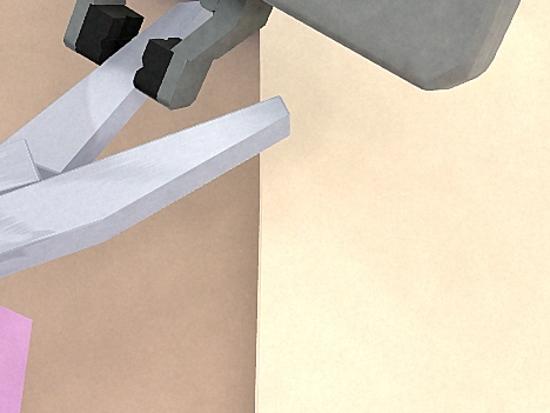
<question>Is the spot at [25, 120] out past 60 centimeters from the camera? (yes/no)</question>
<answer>no</answer>
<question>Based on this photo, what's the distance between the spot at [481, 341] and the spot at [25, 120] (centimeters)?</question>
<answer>about 18.3 centimeters</answer>
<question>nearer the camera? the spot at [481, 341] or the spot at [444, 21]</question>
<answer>the spot at [444, 21]</answer>
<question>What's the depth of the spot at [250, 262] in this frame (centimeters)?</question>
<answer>about 32.7 centimeters</answer>
